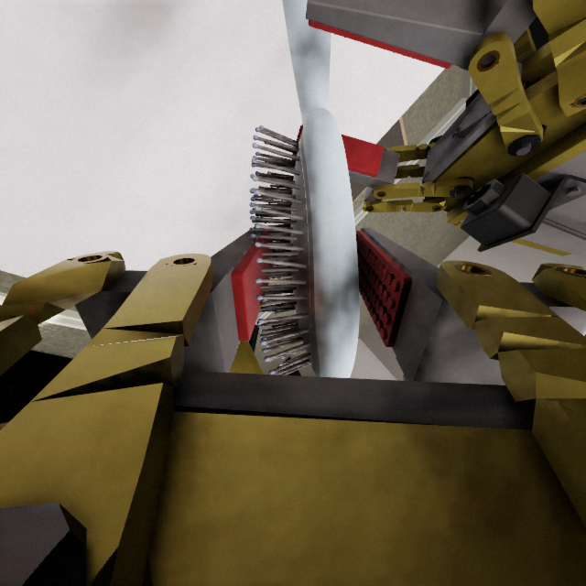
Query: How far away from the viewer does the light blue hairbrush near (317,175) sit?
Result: About 7.2 centimetres.
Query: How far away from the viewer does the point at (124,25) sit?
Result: About 17.1 centimetres.
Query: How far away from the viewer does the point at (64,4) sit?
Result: About 15.5 centimetres.
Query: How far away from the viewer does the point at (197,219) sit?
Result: About 28.4 centimetres.
